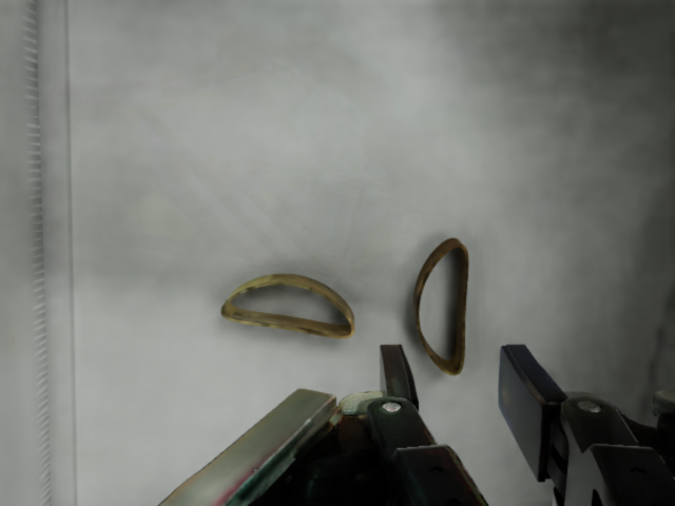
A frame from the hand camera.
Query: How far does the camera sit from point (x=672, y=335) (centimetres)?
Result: 22.1 cm
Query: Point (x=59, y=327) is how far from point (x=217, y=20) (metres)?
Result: 0.139 m
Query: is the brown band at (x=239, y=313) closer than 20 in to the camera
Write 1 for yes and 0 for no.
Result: 1
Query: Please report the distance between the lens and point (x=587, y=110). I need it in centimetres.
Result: 20.1 cm
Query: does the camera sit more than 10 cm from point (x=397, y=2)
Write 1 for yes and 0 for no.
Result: 1
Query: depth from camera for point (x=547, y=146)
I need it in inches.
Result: 8.0 in
